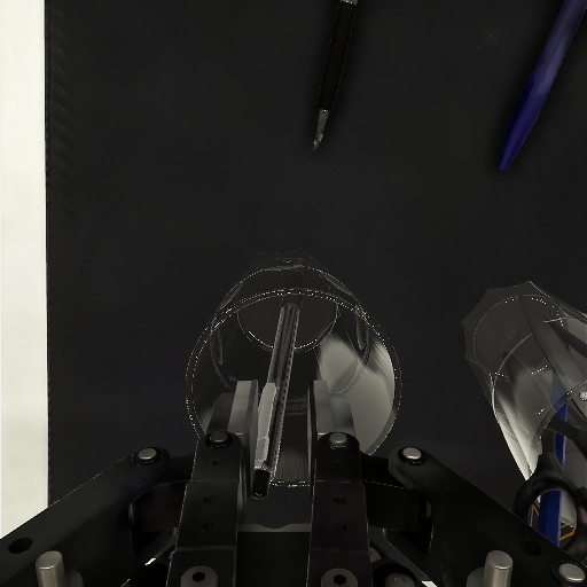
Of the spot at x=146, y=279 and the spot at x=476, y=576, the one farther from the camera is the spot at x=146, y=279.
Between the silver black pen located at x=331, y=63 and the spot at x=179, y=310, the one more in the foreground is the silver black pen located at x=331, y=63.
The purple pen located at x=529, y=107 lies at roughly 0.29 m from the camera.
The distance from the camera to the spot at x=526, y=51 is 0.29 m.
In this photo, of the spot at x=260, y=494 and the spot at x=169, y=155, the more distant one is the spot at x=169, y=155.
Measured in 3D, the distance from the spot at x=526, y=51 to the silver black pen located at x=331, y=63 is 0.10 m.
